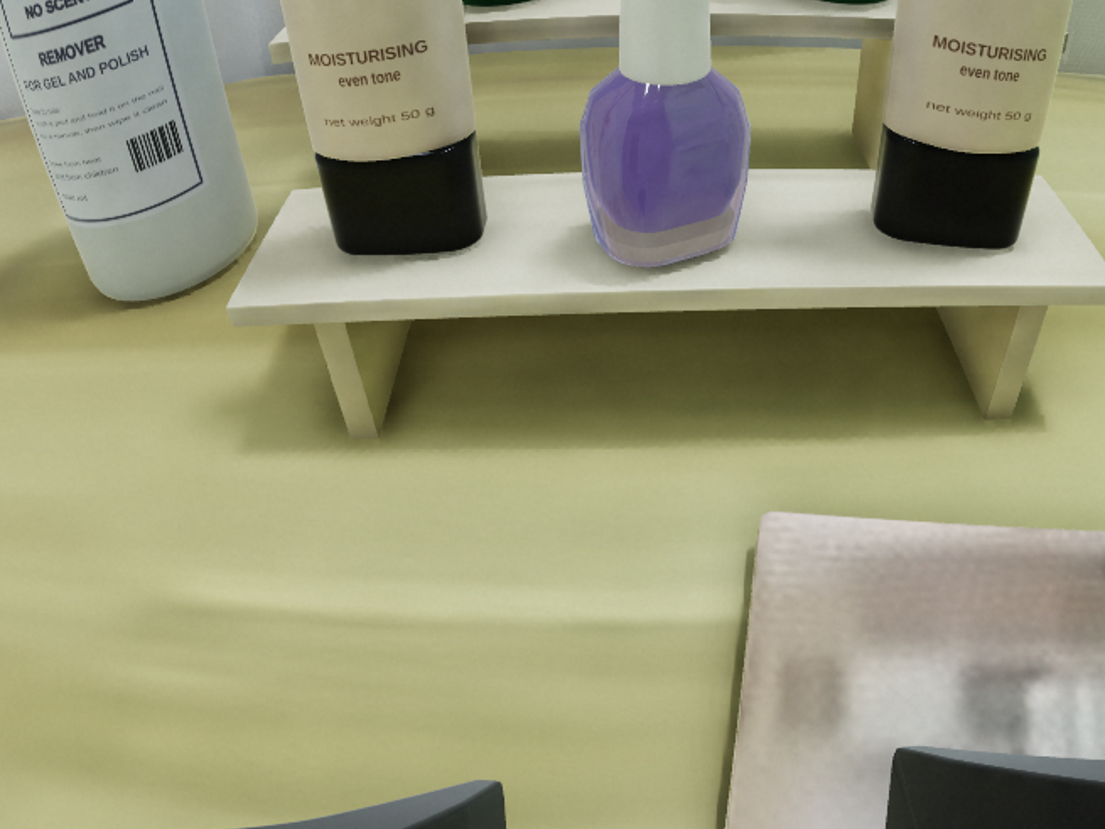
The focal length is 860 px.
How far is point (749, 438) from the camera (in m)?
0.194
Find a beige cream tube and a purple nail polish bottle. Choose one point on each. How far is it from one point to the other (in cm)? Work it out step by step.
Beige cream tube: pixel (366, 68), depth ≈ 14.6 cm
Purple nail polish bottle: pixel (667, 198), depth ≈ 15.9 cm
Difference in the image plane ≈ 6.0 cm
Depth difference = 15.9 - 14.6 = 1.3 cm
Straight-line distance = √(difference in the image plane² + depth difference²) = √(6.0² + 1.3²) = 6.1 cm
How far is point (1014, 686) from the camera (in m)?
0.134
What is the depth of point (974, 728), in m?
0.129
